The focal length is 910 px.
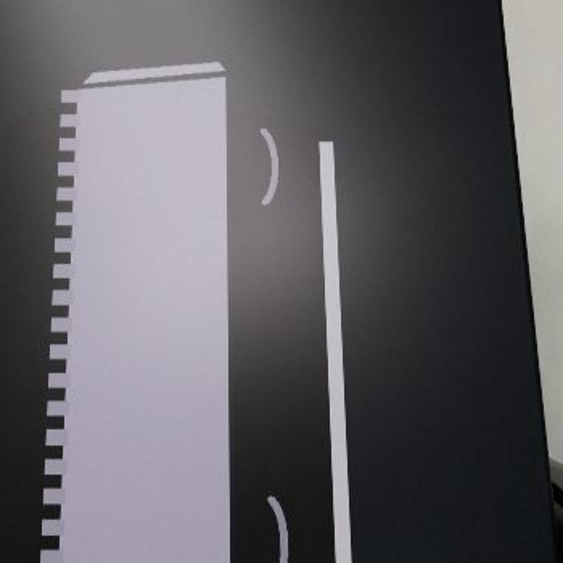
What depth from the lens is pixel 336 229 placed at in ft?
0.244

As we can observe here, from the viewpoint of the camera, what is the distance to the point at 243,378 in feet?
0.230

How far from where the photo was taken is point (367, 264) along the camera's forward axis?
74 mm

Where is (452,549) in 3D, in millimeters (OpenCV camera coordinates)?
(12, 20, 68)

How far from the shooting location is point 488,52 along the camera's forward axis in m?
0.081

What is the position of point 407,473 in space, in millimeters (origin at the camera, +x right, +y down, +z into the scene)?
(9, 14, 69)

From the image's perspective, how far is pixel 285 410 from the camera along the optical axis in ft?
0.229

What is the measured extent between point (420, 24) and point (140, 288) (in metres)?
0.033

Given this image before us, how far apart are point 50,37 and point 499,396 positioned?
4.7 centimetres

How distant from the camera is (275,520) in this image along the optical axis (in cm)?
6.7

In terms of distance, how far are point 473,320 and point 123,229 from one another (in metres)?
0.029

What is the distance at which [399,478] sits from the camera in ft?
0.226

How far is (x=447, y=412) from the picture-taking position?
0.232 feet

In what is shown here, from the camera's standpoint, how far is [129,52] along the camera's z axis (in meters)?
0.078

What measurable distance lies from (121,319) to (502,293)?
30mm

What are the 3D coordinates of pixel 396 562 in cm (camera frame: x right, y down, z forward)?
(0.8, 2.0, 6.7)
